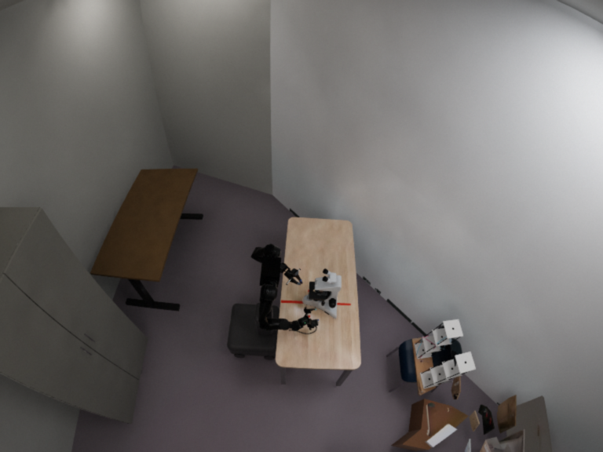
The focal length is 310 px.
Say whether the chair at <410, 367> is located less than 4 m from the camera that shot this. (yes/no)
Answer: yes
If I drew a straight line from the chair at <410, 367> to the surface at <303, 443>, how long would it be, in m?
Answer: 1.12
Depth of the surface at <411, 447> from the viewer, in m?
Answer: 1.96
Distance of the surface at <367, 407> from camera < 1 m? (yes/no)
Answer: no
Out of the surface at <183, 418> and the surface at <84, 352>, which is closer in?
Answer: surface at <84, 352>
